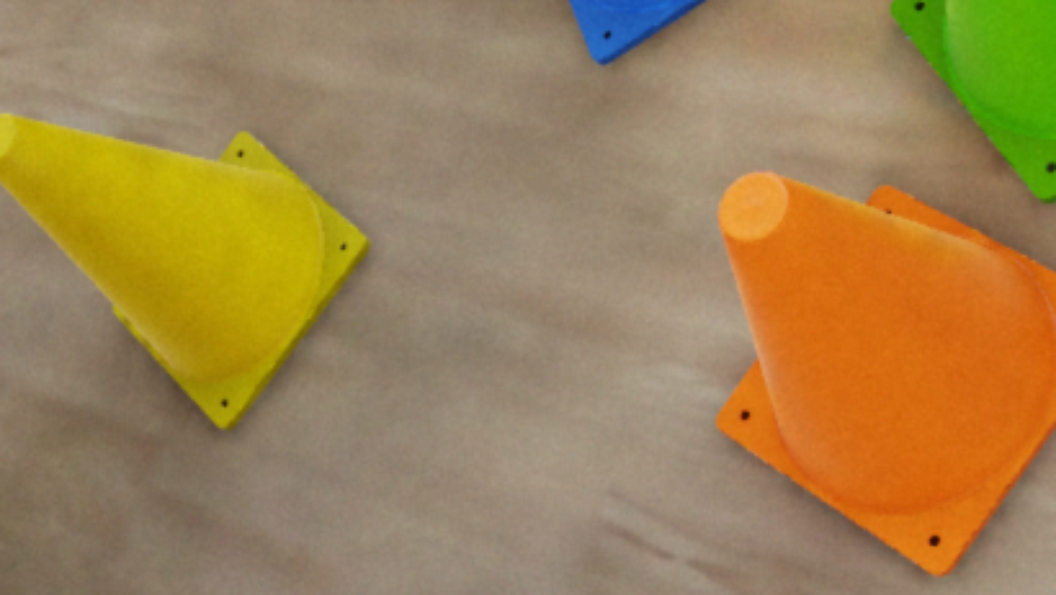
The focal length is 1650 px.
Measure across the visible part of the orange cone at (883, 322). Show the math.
True size ≈ 12.9 cm
Endpoints: (782, 473), (955, 218)
Size in pixels = √((955 - 782)² + (473 - 218)²) = 308 px
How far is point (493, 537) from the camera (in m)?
0.781
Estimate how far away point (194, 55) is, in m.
0.971
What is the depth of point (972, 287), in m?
0.620
